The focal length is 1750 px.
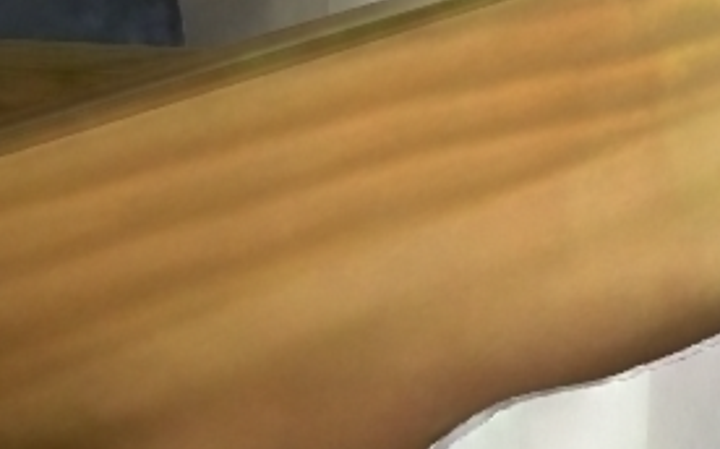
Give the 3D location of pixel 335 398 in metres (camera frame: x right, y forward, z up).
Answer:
(-0.003, 0.208, -0.021)

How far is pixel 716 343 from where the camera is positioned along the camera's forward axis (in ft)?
0.80

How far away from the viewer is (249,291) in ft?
0.65

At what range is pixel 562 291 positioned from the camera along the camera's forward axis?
0.23 m

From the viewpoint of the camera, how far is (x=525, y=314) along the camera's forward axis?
22.9 centimetres

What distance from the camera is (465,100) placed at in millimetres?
218

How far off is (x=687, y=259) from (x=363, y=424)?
64 mm

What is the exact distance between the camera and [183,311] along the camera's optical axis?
0.19 meters

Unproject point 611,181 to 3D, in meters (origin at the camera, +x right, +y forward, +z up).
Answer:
(0.034, 0.238, 0.006)

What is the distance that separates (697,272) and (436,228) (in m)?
0.05

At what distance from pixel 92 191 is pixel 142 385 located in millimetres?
22

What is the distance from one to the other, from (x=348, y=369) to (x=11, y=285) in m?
0.05

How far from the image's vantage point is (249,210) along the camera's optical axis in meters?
0.20

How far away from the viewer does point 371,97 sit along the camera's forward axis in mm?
208

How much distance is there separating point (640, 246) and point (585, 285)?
12mm

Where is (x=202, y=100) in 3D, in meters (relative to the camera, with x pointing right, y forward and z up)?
(-0.017, 0.191, 0.013)

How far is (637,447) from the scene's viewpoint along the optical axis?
0.758 ft
